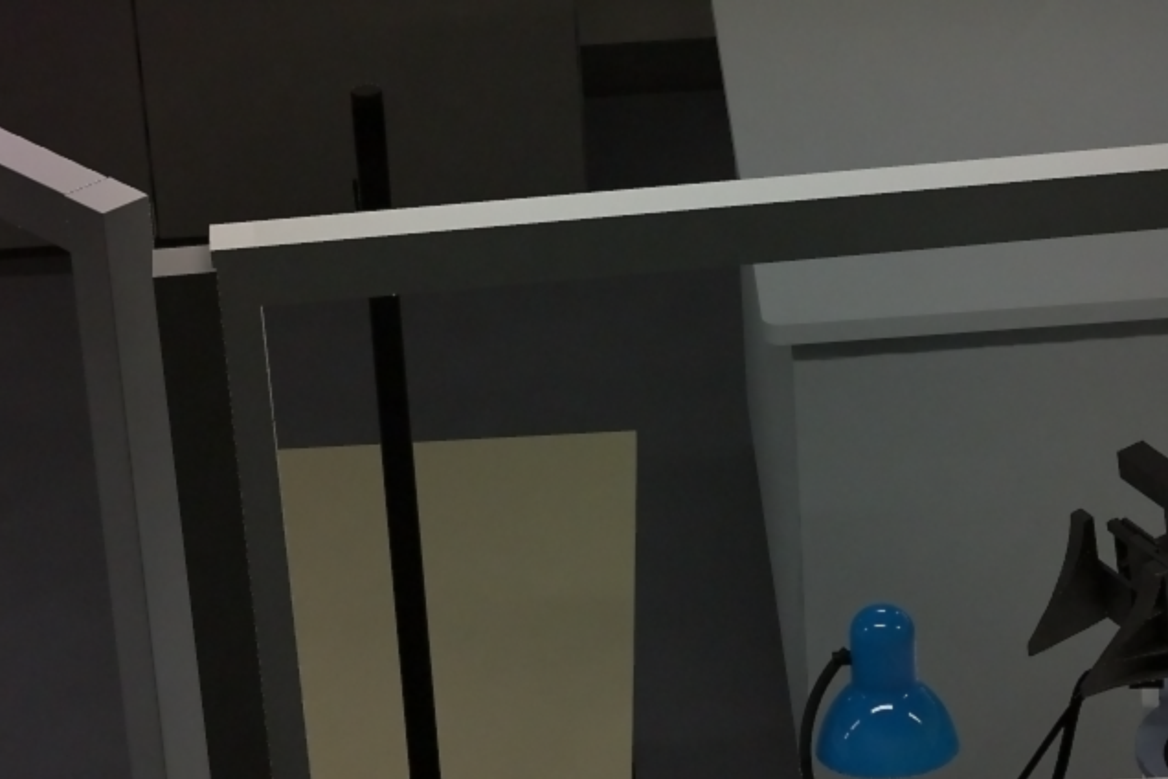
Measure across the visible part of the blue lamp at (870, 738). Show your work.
True size ≈ 12.6 cm
Endpoints: (799, 762), (949, 713)
Size in the image = √((949 - 799)² + (762 - 713)²) = 158 px
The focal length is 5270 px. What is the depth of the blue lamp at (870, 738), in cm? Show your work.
Distance = focal length × true size / size in the image = 5270 × 12.6 / 158 = 420.3 cm
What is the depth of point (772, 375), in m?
5.959
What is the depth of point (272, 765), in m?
2.780
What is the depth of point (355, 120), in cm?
422.4
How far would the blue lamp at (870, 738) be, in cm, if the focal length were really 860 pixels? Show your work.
Distance = focal length × true size / size in the image = 860 × 12.6 / 158 = 68.6 cm
